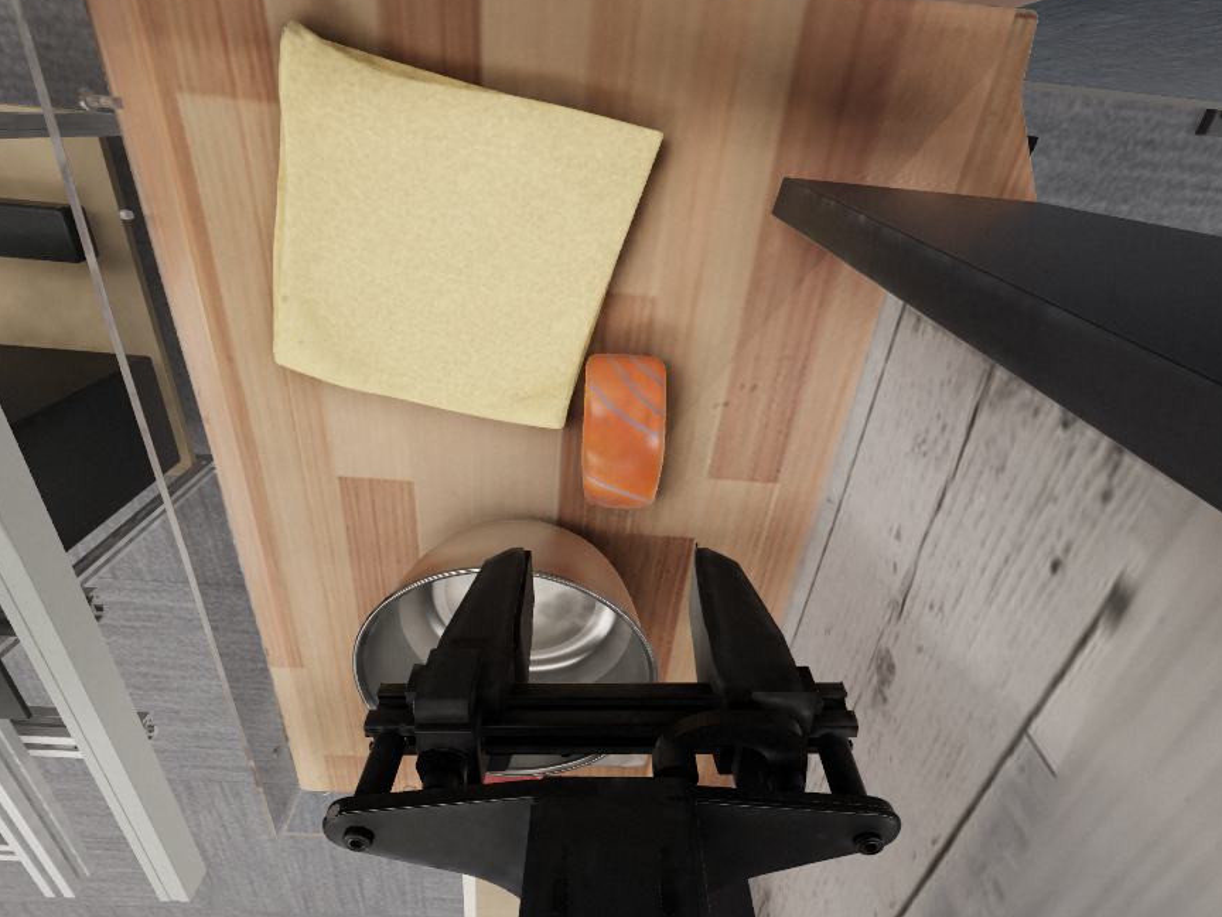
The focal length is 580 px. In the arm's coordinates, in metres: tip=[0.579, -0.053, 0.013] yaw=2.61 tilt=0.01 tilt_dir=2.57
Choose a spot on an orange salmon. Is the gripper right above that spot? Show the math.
Orange salmon: at (623, 476)
Spot straight below the gripper: (609, 477)
Gap right in the image ≈ 0.005 m
Gap up in the image ≈ 0.001 m
Image right, in the arm's axes = (cos(yaw), sin(yaw)) = (cos(2.61), sin(2.61)) = (-0.862, 0.507)
Image up, in the arm's axes = (-sin(yaw), cos(yaw)) = (-0.507, -0.862)
Move = gap right · image right + gap up · image up = 0.005 · (-0.862, 0.507) + 0.001 · (-0.507, -0.862) = (-0.005, 0.002) m
Goal = tip + move = (0.579, -0.053) + (-0.005, 0.002) = (0.574, -0.051) m
Distance to move = √((-0.005)² + 0.002²) = 0.005 m
Lined up (within 0.02 m)? 0.005 < 0.02, so yes
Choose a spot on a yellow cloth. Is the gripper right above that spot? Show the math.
Yellow cloth: at (485, 251)
Spot straight below the gripper: (609, 477)
Gap right in the image ≈ -0.039 m
Gap up in the image ≈ 0.074 m
Image right, in the arm's axes = (cos(yaw), sin(yaw)) = (cos(2.61), sin(2.61)) = (-0.862, 0.507)
Image up, in the arm's axes = (-sin(yaw), cos(yaw)) = (-0.507, -0.862)
Move = gap right · image right + gap up · image up = -0.039 · (-0.862, 0.507) + 0.074 · (-0.507, -0.862) = (-0.004, -0.084) m
Goal = tip + move = (0.579, -0.053) + (-0.004, -0.084) = (0.575, -0.137) m
Distance to move = √((-0.004)² + (-0.084)²) = 0.084 m
Lined up (within 0.02 m)? 0.084 ≥ 0.02, so no
